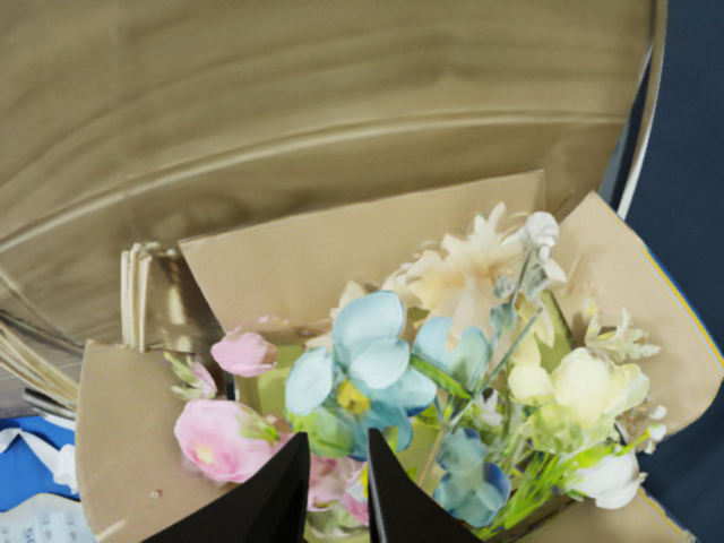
[INFO] the blue artificial flower sprig at (434, 334) z distance from camera: 15.0 cm
[INFO] the pale blue flower at (368, 376) z distance from camera: 12.6 cm
[INFO] the white ribbon at (37, 444) z distance from camera: 21.0 cm
[INFO] the spot at (500, 91) z distance from camera: 14.3 cm
[INFO] the spot at (144, 268) z distance from camera: 13.8 cm
[INFO] the spot at (608, 503) z distance from camera: 11.6 cm
